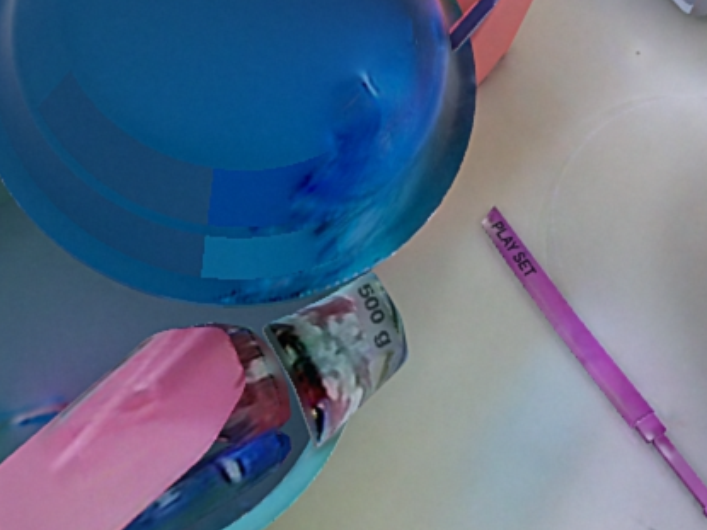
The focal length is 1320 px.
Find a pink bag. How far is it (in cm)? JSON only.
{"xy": [96, 469], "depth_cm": 116.9}
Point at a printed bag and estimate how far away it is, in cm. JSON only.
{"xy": [339, 357], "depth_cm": 124.5}
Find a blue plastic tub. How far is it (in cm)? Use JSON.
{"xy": [275, 169], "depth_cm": 116.0}
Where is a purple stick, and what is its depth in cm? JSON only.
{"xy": [607, 365], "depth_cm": 146.7}
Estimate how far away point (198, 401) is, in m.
1.196
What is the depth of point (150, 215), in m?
1.178
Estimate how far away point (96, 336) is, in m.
1.291
